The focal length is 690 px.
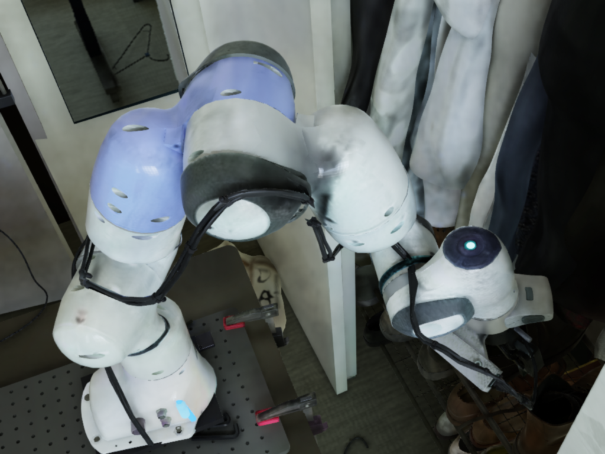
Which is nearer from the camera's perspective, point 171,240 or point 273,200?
point 273,200

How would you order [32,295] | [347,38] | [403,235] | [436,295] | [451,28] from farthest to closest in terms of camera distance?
[32,295] → [347,38] → [451,28] → [436,295] → [403,235]

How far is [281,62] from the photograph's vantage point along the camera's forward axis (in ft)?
2.332

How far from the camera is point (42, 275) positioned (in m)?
2.154

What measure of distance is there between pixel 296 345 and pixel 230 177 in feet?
5.130

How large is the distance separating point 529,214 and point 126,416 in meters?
0.696

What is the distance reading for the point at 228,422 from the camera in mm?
1166

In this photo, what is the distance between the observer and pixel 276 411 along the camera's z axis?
1.144 meters

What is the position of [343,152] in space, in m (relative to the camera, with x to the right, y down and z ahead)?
(0.039, -0.072, 0.664)

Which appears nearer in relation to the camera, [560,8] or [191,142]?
[191,142]

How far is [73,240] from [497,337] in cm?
180.7

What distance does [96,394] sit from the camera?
1.104m

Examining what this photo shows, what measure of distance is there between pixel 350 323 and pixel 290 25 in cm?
88.9

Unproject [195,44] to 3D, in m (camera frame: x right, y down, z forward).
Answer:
(-0.305, -0.521, 1.985)

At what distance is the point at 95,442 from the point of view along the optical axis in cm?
111.9

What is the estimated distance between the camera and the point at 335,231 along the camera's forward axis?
740 mm

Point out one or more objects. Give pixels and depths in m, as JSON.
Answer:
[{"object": "wire shoe rack", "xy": [410, 396], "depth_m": 1.861}]

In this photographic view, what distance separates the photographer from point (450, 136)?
1.032 metres
